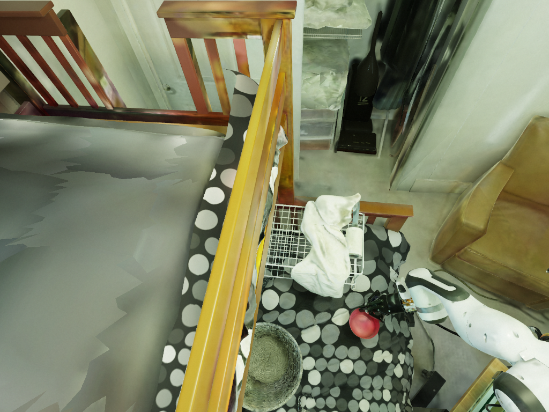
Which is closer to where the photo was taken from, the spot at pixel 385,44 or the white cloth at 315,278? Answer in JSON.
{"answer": "white cloth at 315,278"}
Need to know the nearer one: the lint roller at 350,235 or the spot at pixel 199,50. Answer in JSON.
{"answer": "lint roller at 350,235"}
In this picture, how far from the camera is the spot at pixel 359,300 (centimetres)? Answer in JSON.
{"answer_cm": 139}
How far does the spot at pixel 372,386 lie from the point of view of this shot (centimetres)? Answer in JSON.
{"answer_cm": 124}
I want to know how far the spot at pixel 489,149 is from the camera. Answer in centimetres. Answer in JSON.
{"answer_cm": 214}
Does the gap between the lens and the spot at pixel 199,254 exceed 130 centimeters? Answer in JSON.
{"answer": false}
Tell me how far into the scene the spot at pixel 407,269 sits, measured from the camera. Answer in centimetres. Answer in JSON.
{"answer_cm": 227}
